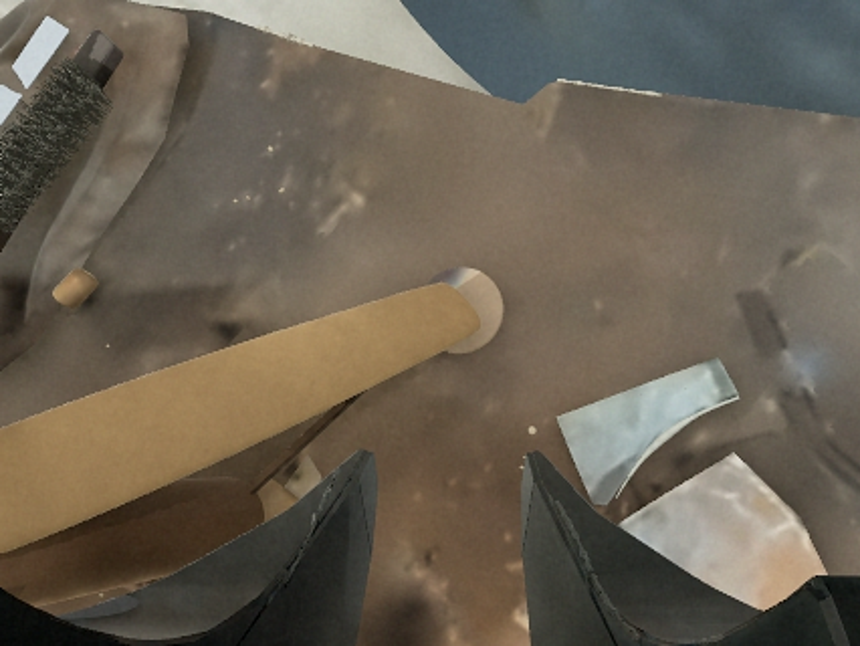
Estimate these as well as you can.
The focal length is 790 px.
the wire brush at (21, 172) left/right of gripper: Left.
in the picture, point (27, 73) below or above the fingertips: Above.
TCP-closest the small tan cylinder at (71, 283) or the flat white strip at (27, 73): The small tan cylinder.
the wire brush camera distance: 36.0 cm.
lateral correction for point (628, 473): Right.
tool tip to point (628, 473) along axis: 11.4 cm.
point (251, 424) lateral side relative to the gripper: Left.
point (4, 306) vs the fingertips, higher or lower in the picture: Higher.
